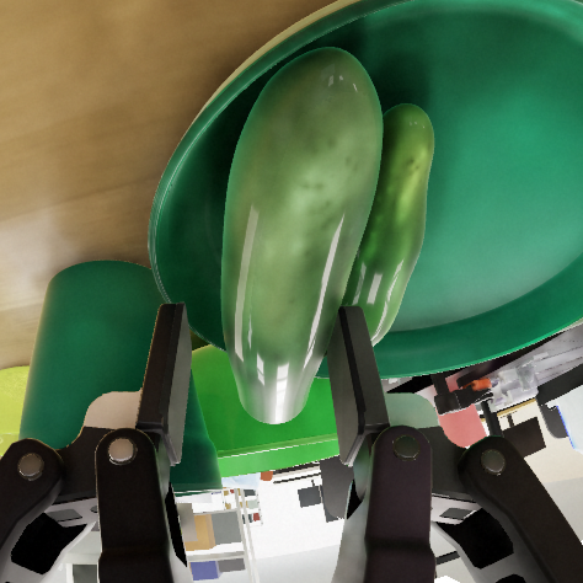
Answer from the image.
From where the camera is, is the green vegetable located at x=315, y=154 the more distant one compared to point x=531, y=121? Answer: nope
Compute the depth difference, point x=55, y=370 minus point x=251, y=185. Answer in mm. Answer: about 34 mm
Work out how far point x=407, y=472 is from the camera's viewpoint. Answer in mm. Answer: about 68 mm
Depth estimate for point x=81, y=405, please. Answer in mm. Answer: about 102 mm
